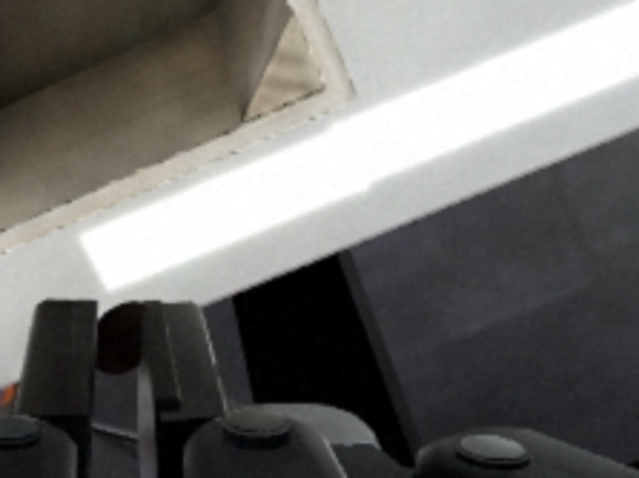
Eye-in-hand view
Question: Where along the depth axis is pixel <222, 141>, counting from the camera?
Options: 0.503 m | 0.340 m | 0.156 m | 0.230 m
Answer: 0.230 m

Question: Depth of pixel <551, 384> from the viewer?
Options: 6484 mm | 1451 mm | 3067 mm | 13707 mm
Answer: 1451 mm

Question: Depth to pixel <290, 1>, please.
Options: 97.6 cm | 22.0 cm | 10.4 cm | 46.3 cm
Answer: 22.0 cm

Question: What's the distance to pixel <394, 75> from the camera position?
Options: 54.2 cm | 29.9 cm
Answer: 29.9 cm

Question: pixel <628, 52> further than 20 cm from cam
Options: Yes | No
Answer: Yes

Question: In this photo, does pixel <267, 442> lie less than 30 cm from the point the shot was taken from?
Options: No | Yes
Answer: Yes

